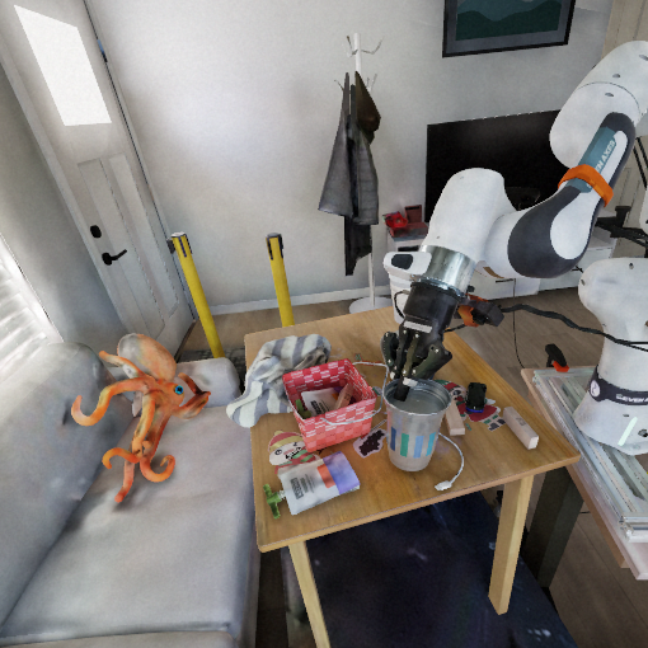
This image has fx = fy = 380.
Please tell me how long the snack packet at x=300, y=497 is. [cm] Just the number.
11

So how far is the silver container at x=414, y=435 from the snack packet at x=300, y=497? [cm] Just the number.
19

